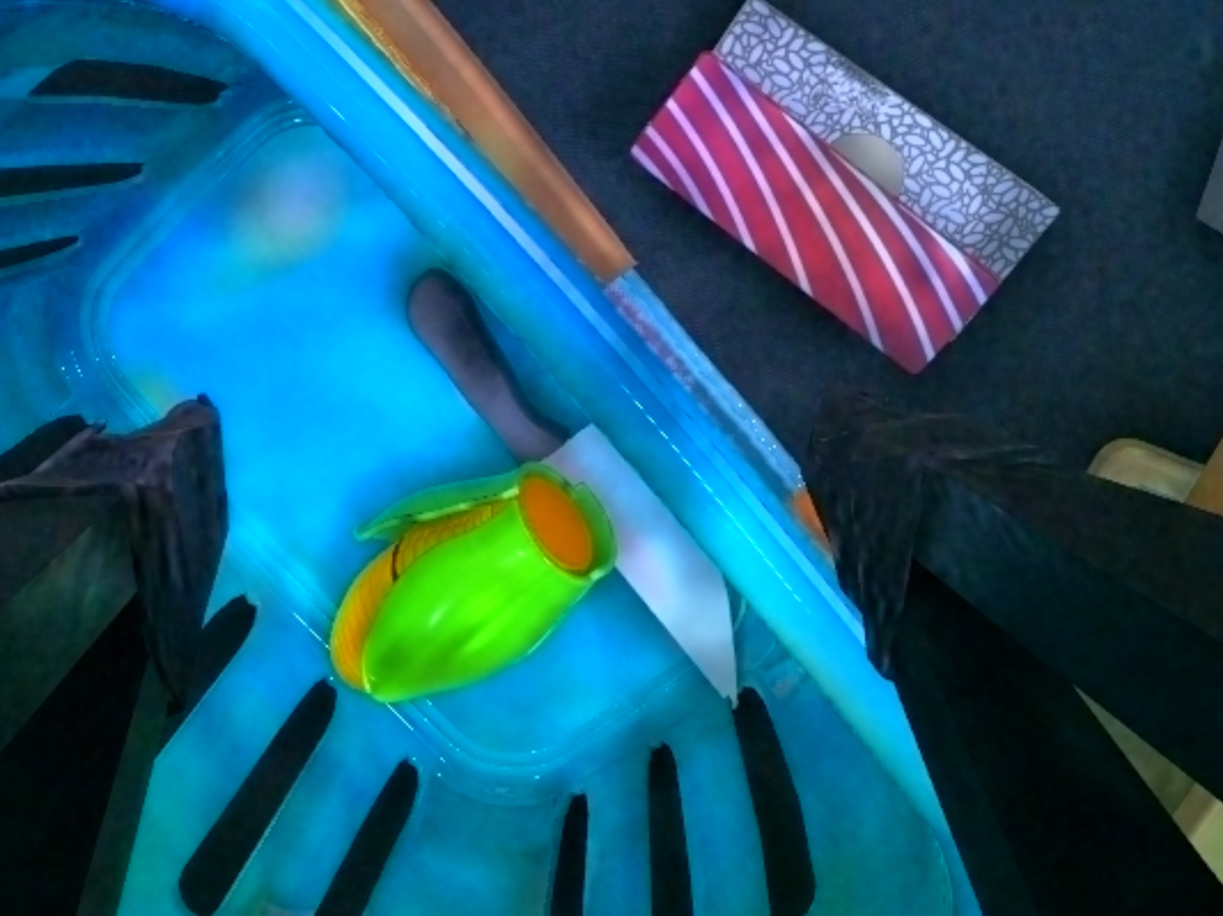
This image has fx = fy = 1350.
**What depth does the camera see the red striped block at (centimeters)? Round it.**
27 cm

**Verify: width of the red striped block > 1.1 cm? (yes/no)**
Yes

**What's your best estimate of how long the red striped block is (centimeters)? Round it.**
8 cm

